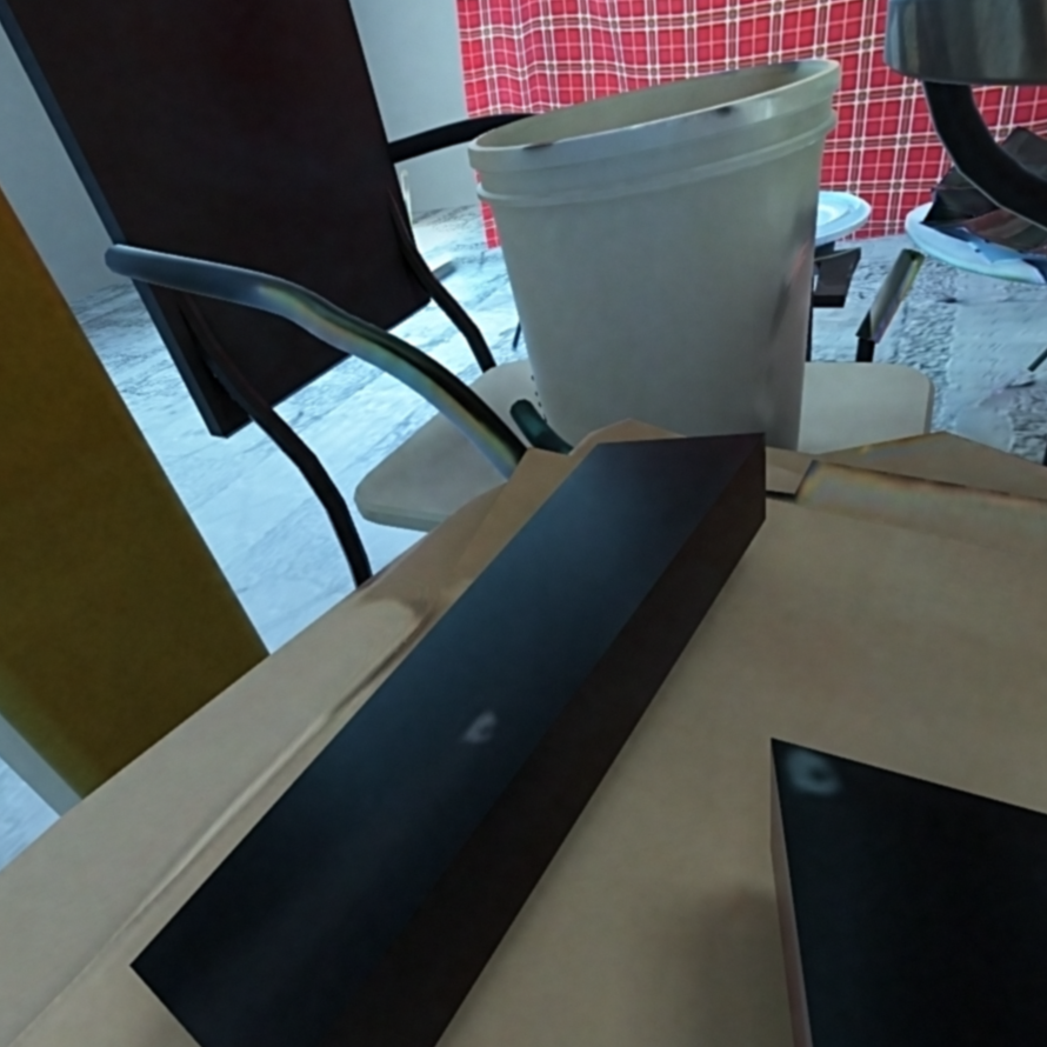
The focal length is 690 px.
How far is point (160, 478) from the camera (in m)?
0.457
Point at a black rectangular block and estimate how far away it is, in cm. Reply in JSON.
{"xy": [392, 839], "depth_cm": 12.1}
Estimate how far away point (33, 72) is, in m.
0.507
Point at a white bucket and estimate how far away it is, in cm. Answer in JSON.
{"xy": [700, 272], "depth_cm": 39.6}
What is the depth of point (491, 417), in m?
0.425
